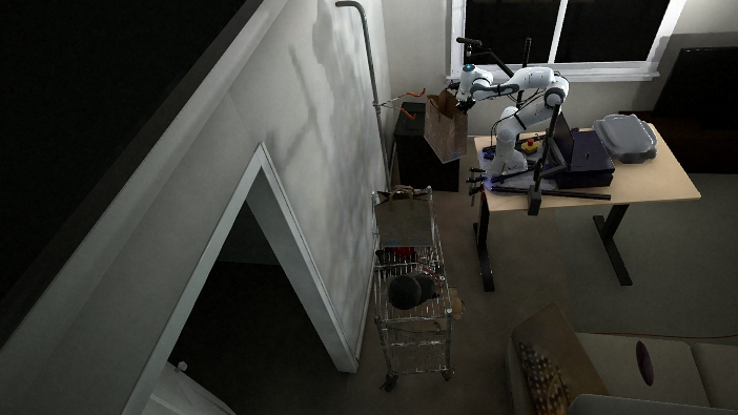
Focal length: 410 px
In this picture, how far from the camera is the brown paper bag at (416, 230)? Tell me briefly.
Depth: 2.32 m.
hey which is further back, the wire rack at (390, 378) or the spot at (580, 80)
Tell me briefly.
I think the spot at (580, 80).
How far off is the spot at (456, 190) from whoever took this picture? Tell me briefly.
3.95 m from the camera.
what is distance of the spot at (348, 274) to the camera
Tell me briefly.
The spot at (348, 274) sits about 2.71 m away.
